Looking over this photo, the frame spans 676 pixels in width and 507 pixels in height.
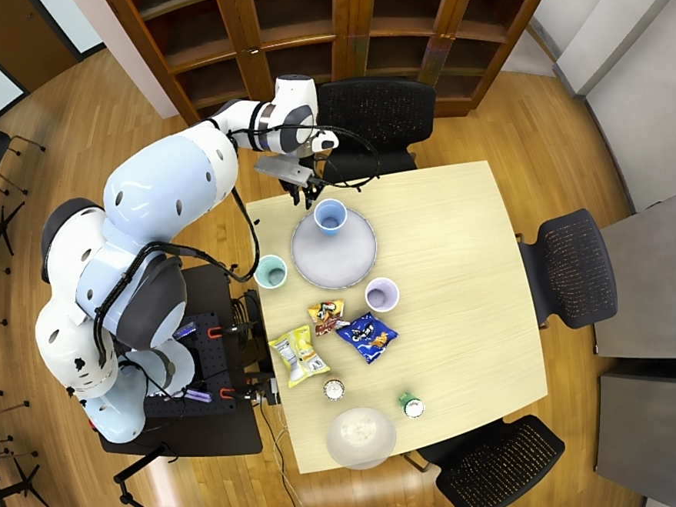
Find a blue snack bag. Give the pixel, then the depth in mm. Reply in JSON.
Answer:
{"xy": [364, 341], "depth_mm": 855}

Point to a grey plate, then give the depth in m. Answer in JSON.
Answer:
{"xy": [311, 244], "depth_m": 0.955}

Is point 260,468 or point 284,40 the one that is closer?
point 284,40

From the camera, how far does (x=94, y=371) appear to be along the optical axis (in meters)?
0.274

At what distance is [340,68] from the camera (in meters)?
1.301

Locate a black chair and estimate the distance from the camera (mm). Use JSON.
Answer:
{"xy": [481, 436], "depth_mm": 1045}

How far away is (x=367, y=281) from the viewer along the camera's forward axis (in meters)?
0.937

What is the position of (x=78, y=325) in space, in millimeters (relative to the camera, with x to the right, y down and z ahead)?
(-289, 80, 249)

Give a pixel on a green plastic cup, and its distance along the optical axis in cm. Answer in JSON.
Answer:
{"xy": [270, 271], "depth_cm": 93.1}

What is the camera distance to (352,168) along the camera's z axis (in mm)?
1352

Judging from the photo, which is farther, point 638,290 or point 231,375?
point 638,290

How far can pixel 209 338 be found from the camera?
2.684 feet

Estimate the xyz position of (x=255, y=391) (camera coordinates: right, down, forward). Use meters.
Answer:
(-0.239, 0.404, 0.815)

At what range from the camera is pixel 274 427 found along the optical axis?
146.2 cm

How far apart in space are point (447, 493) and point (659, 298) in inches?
58.16

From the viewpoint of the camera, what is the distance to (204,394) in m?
0.757

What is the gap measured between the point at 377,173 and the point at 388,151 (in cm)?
81.0

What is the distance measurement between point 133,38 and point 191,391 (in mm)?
1301

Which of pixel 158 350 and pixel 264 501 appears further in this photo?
pixel 264 501

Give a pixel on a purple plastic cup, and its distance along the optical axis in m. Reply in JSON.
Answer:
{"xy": [385, 301], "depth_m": 0.912}

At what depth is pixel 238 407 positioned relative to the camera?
0.788 meters

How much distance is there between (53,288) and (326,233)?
760mm
